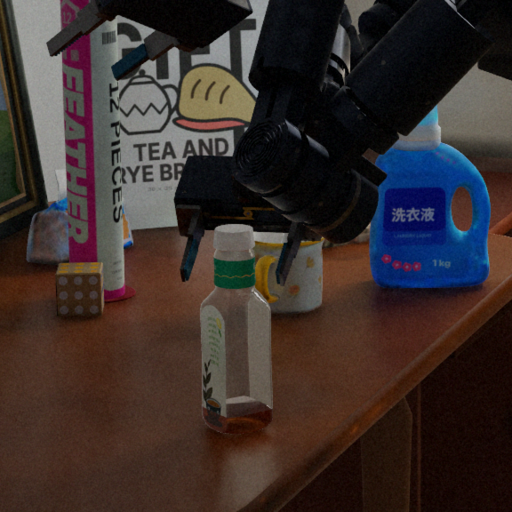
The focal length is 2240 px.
longest side of the clear bottle at pixel (244, 331) - 0.6 feet
the clear bottle at pixel (244, 331) est. width - 0.2 feet
the patterned beige block grip opening - 0.2 feet
